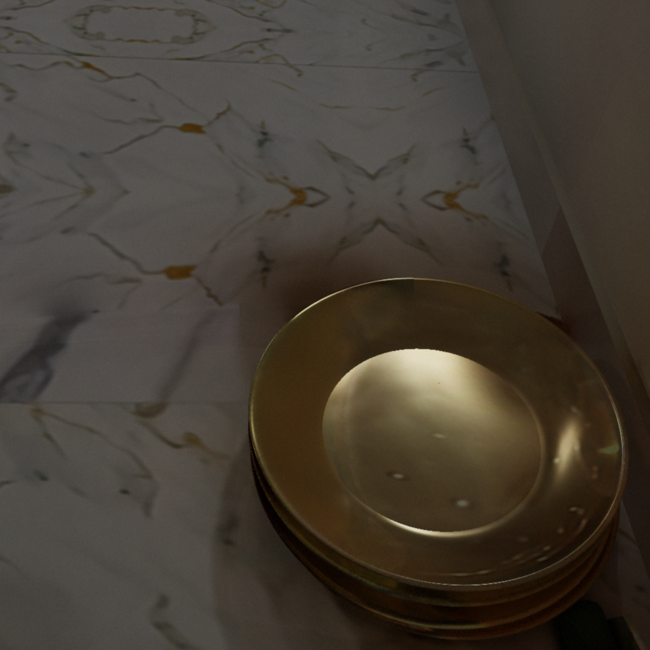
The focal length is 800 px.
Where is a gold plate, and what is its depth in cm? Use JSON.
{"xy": [390, 468], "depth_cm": 65.5}
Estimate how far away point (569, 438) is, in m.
0.677
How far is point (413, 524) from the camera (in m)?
0.622
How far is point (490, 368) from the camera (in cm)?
73.4
